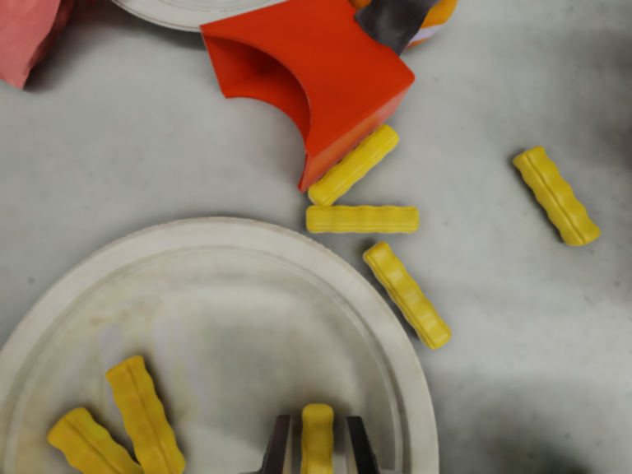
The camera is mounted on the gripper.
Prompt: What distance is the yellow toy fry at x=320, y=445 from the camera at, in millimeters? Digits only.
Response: 98

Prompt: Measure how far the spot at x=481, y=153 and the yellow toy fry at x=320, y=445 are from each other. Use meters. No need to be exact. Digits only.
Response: 0.16

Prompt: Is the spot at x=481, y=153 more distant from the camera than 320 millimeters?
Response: No

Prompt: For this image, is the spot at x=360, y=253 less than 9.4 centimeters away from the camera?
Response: No

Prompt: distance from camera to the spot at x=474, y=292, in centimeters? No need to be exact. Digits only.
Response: 12

